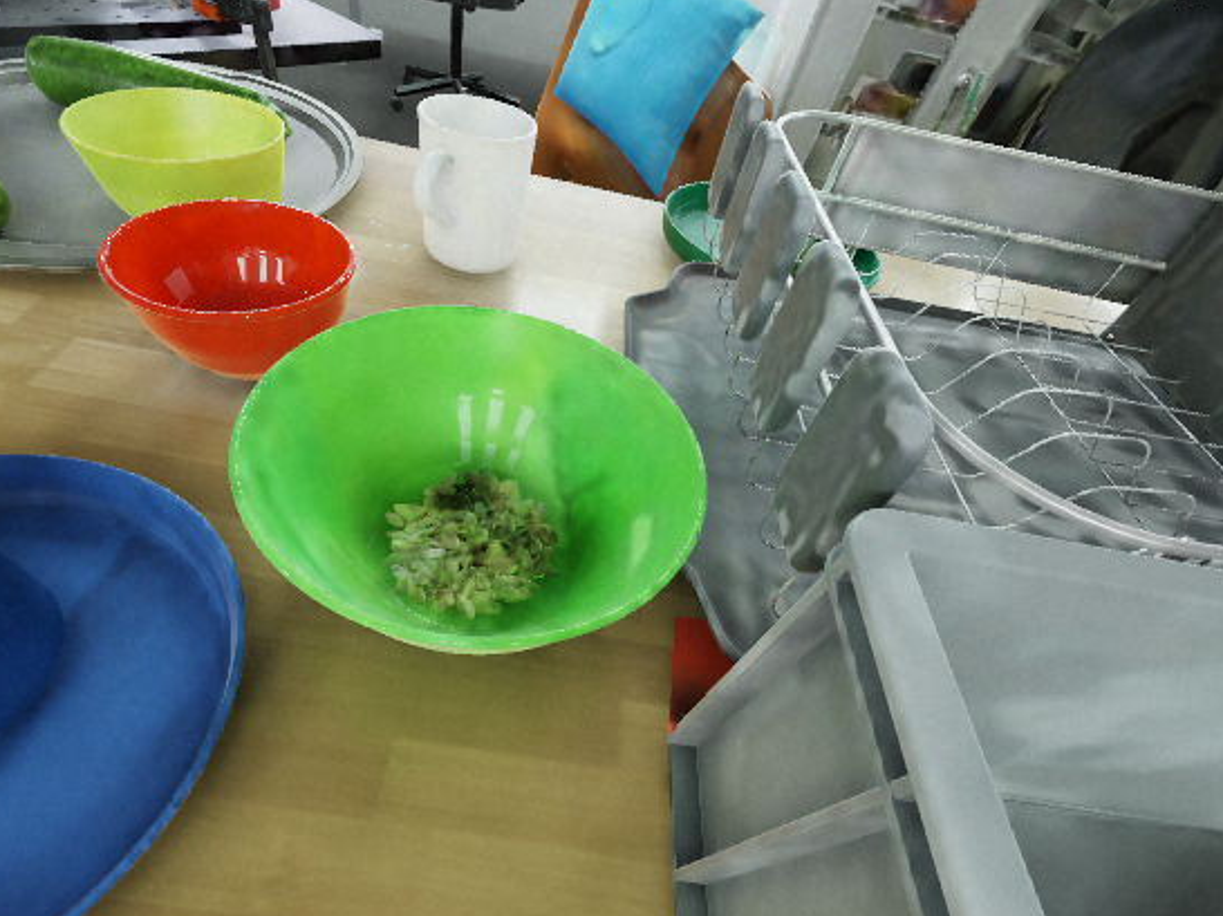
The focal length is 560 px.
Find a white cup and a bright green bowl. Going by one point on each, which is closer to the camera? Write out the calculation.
White cup: pixel (458, 178), depth ≈ 33.6 cm
Bright green bowl: pixel (579, 413), depth ≈ 25.3 cm
Comparison: 25.3 < 33.6
Closer to the camera: bright green bowl
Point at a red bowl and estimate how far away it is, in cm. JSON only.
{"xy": [202, 285], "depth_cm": 30.0}
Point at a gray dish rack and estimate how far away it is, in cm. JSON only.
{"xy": [1040, 198], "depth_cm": 34.6}
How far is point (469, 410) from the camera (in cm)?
26.1
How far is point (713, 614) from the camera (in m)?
0.21
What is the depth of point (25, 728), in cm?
17.5
